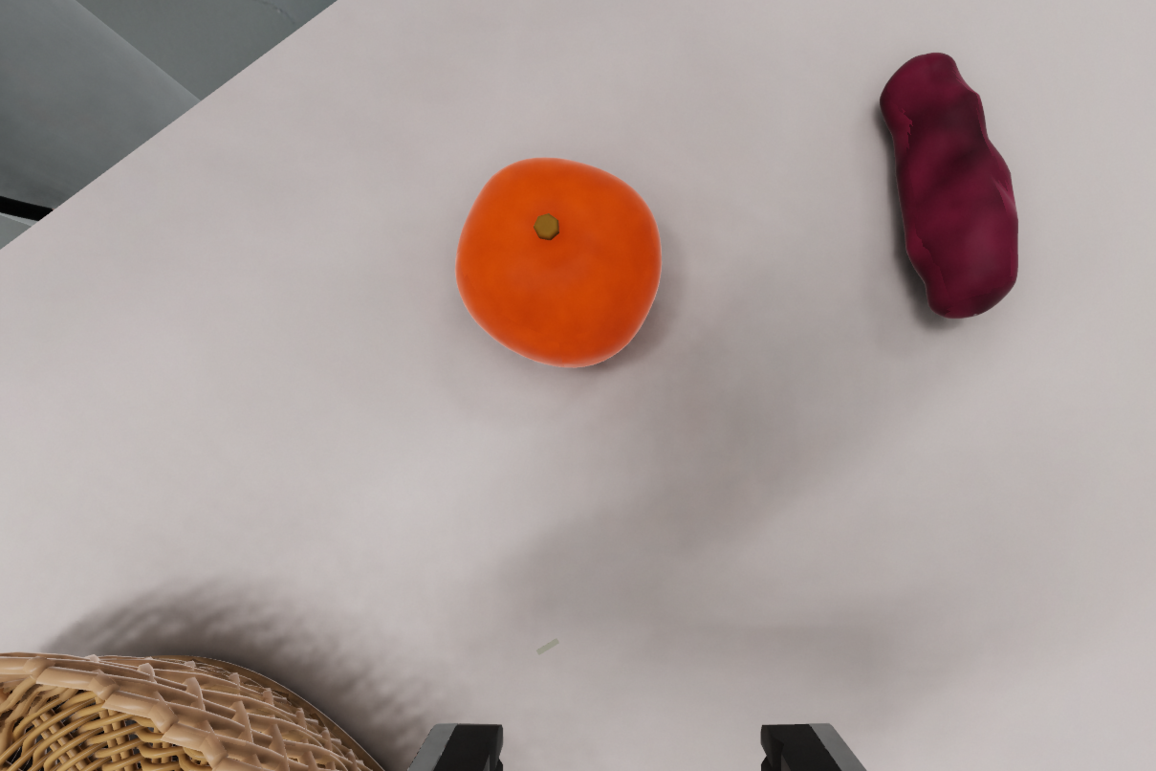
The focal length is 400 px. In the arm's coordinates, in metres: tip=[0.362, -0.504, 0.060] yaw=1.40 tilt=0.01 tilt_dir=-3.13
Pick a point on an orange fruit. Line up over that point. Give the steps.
Orange fruit: pixel (540, 220)
Going straight down, the gripper lands at: (619, 598)
Error right in the picture ≈ -0.026 m
Error up in the picture ≈ 0.139 m
Picture right, in the arm's axes = (cos(yaw), sin(yaw)) = (cos(1.40), sin(1.40)) = (0.170, 0.985)
Picture up, in the arm's axes = (-sin(yaw), cos(yaw)) = (-0.985, 0.170)
Move = error right · picture right + error up · picture up = -0.026 · (0.170, 0.985) + 0.139 · (-0.985, 0.170) = (-0.141, -0.002) m
Target = tip + move = (0.362, -0.504) + (-0.141, -0.002) = (0.221, -0.506) m
Distance to move = √((-0.141)² + (-0.002)²) = 0.141 m
Lined up already (within 0.02 m)? 0.141 ≥ 0.02, so no
